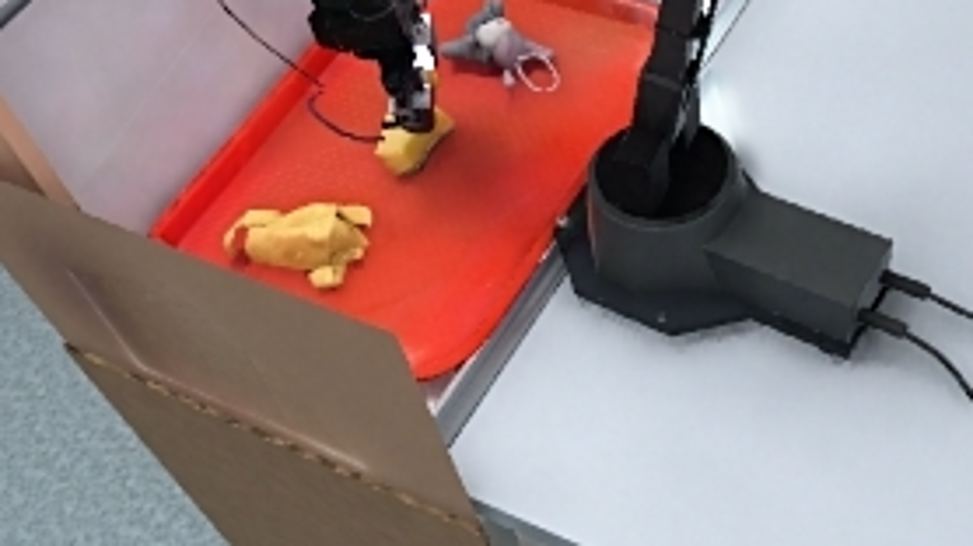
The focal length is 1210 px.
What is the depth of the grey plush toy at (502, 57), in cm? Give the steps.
Physical size: about 8.2 cm
Endpoints: (465, 21), (535, 90)
Size in the image = sqrt((535 - 465)^2 + (90 - 21)^2) = 98 px
Distance = focal length * physical size / size in the image = 1210 * 8.2 / 98 = 101.2 cm
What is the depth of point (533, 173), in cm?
93.3
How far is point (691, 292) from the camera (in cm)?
81.9
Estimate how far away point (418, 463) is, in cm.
75.9
